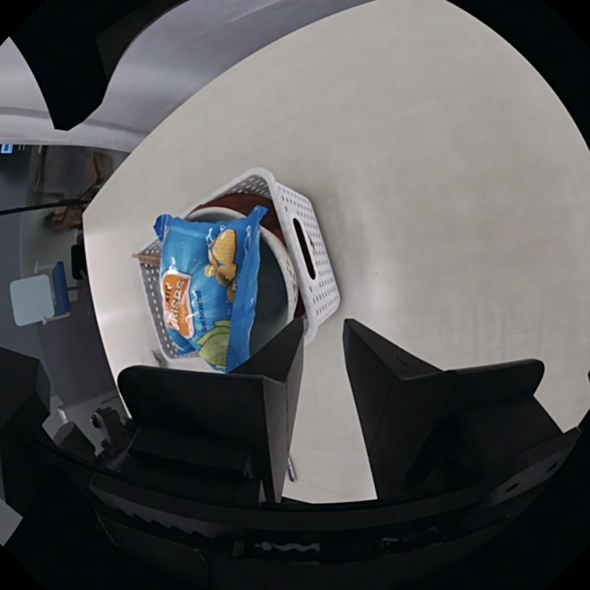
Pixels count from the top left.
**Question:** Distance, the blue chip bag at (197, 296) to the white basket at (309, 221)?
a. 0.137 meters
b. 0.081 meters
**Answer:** a

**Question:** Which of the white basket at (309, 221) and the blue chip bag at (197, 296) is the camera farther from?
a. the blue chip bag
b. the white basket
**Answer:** b

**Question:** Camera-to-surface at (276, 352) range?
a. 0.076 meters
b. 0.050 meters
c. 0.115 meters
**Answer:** a

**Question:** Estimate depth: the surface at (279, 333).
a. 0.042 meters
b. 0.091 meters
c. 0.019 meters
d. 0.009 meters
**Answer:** b

